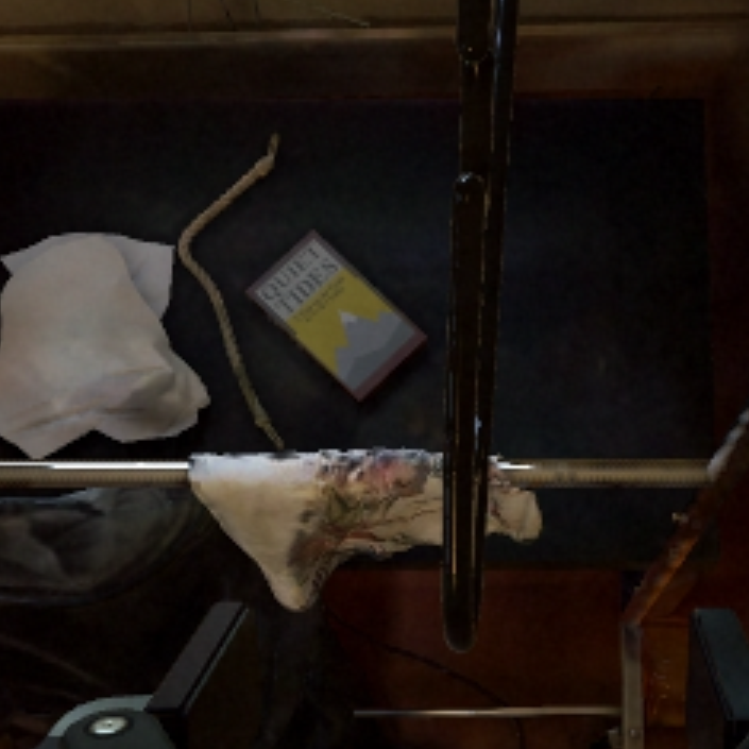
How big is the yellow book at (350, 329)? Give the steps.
True size ~ 18.7 cm
Edges: (280, 260), (395, 374)
Size in the image = sqrt((395 - 280)**2 + (374 - 260)**2) = 162 px
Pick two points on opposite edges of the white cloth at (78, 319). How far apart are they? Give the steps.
True size ~ 22.7 cm
Edges: (64, 236), (97, 429)
Size in the image = sqrt((97 - 64)**2 + (429 - 236)**2) = 196 px
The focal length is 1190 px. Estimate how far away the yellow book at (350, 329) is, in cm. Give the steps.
Distance from the camera = focal length * true size / size in the image = 1190 * 18.7 / 162 = 137.4 cm
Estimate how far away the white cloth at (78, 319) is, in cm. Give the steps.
Distance from the camera = focal length * true size / size in the image = 1190 * 22.7 / 196 = 137.8 cm
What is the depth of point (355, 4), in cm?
182.3
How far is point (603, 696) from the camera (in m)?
1.701
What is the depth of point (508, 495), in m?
0.882
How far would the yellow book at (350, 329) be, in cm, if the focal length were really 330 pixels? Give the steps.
Distance from the camera = focal length * true size / size in the image = 330 * 18.7 / 162 = 38.1 cm
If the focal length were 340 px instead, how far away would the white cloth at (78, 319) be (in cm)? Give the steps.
Distance from the camera = focal length * true size / size in the image = 340 * 22.7 / 196 = 39.4 cm
